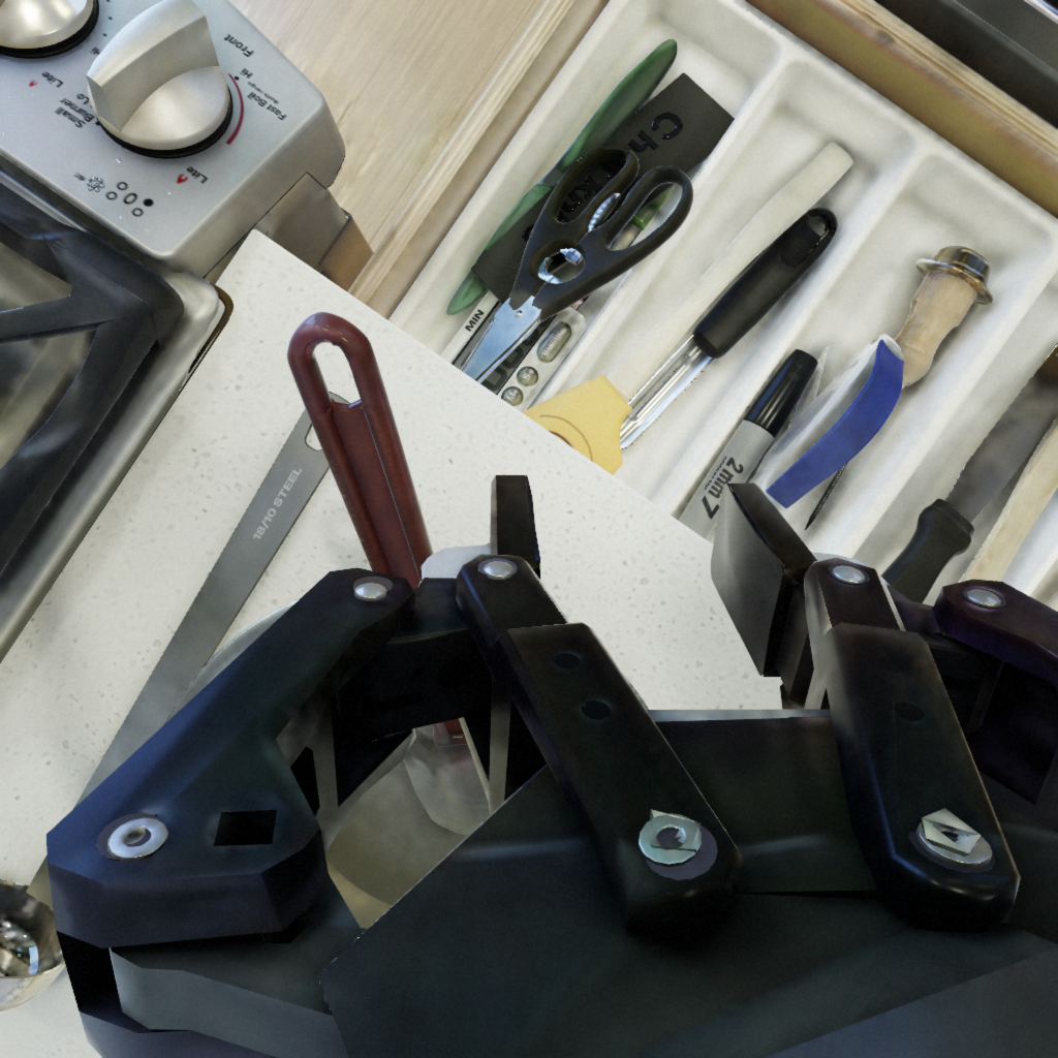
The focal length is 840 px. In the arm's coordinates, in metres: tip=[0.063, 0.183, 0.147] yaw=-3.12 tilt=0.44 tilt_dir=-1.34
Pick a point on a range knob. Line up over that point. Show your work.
Range knob: at (153, 89)
Going straight down, the gripper lands at: (578, 515)
Gap right in the image ≈ -0.169 m
Gap up in the image ≈ 0.162 m
Image right, in the arm's axes = (cos(yaw), sin(yaw)) = (cos(-3.12), sin(-3.12)) = (-1.000, -0.022)
Image up, in the arm's axes = (-sin(yaw), cos(yaw)) = (0.022, -1.000)
Move = gap right × image right + gap up × image up = -0.169 × (-1.000, -0.022) + 0.162 × (0.022, -1.000) = (0.173, -0.158) m
Goal = tip + move = (0.063, 0.183) + (0.173, -0.158) = (0.236, 0.025) m
Distance to move = √(0.173² + (-0.158)²) = 0.234 m
Lined up already (within 0.02 m)? 0.234 ≥ 0.02, so no
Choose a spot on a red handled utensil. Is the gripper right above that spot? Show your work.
Red handled utensil: at (384, 478)
Going straight down, the gripper lands at: (578, 515)
Gap right in the image ≈ -0.057 m
Gap up in the image ≈ 0.009 m
Image right, in the arm's axes = (cos(yaw), sin(yaw)) = (cos(-3.12), sin(-3.12)) = (-1.000, -0.022)
Image up, in the arm's axes = (-sin(yaw), cos(yaw)) = (0.022, -1.000)
Move = gap right × image right + gap up × image up = -0.057 × (-1.000, -0.022) + 0.009 × (0.022, -1.000) = (0.057, -0.008) m
Goal = tip + move = (0.063, 0.183) + (0.057, -0.008) = (0.120, 0.175) m
Distance to move = √(0.057² + (-0.008)²) = 0.058 m
Lined up (within 0.02 m)? 0.058 ≥ 0.02, so no
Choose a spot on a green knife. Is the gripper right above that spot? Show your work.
Green knife: at (599, 122)
Going straight down, the gripper lands at: (578, 515)
Gap right in the image ≈ 0.014 m
Gap up in the image ≈ 0.234 m
Image right, in the arm's axes = (cos(yaw), sin(yaw)) = (cos(-3.12), sin(-3.12)) = (-1.000, -0.022)
Image up, in the arm's axes = (-sin(yaw), cos(yaw)) = (0.022, -1.000)
Move = gap right × image right + gap up × image up = 0.014 × (-1.000, -0.022) + 0.234 × (0.022, -1.000) = (-0.009, -0.234) m
Goal = tip + move = (0.063, 0.183) + (-0.009, -0.234) = (0.054, -0.051) m
Distance to move = √((-0.009)² + (-0.234)²) = 0.234 m
Lined up (within 0.02 m)? 0.234 ≥ 0.02, so no
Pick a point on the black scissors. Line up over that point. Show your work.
Black scissors: at (510, 330)
Going straight down, the gripper lands at: (578, 515)
Gap right in the image ≈ -0.035 m
Gap up in the image ≈ 0.102 m
Image right, in the arm's axes = (cos(yaw), sin(yaw)) = (cos(-3.12), sin(-3.12)) = (-1.000, -0.022)
Image up, in the arm's axes = (-sin(yaw), cos(yaw)) = (0.022, -1.000)
Move = gap right × image right + gap up × image up = -0.035 × (-1.000, -0.022) + 0.102 × (0.022, -1.000) = (0.037, -0.101) m
Goal = tip + move = (0.063, 0.183) + (0.037, -0.101) = (0.100, 0.082) m
Distance to move = √(0.037² + (-0.101)²) = 0.108 m
Lined up already (within 0.02 m)? 0.108 ≥ 0.02, so no
